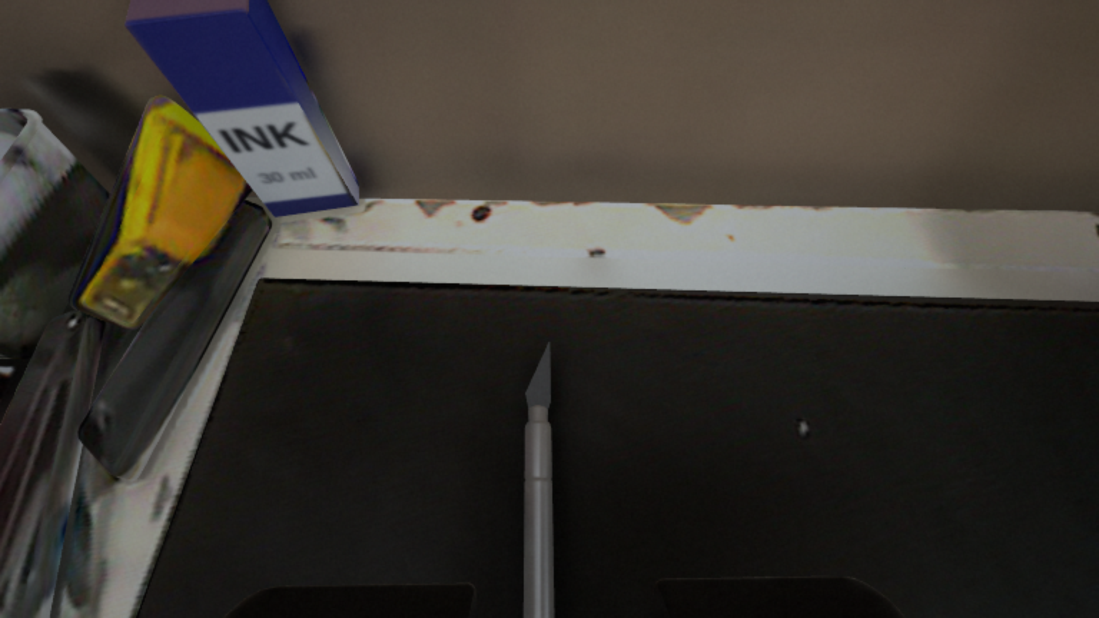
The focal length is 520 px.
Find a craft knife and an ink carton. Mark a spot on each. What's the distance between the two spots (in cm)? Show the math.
Craft knife: pixel (538, 448), depth ≈ 15.9 cm
Ink carton: pixel (285, 170), depth ≈ 22.3 cm
Difference across the image ≈ 14.9 cm
Depth difference = 22.3 - 15.9 = 6.4 cm
Total distance = √(difference across the image² + depth difference²) = √(14.9² + 6.4²) = 16.2 cm
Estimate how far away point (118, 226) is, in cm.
19.3
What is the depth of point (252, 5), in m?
0.166
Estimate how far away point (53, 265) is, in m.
0.213
